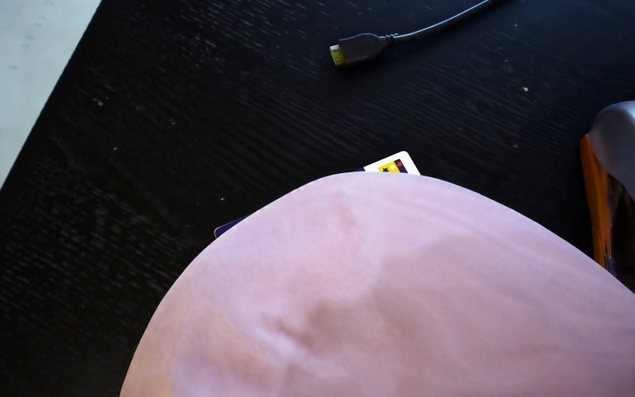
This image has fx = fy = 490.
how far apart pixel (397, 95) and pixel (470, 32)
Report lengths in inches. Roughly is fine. 3 inches
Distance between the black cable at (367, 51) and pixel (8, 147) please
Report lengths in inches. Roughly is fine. 10 inches
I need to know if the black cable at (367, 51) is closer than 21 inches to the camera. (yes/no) Yes
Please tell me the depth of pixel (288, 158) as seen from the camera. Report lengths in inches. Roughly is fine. 13 inches
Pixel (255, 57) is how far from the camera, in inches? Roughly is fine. 14 inches
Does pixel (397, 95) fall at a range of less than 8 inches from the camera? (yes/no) No
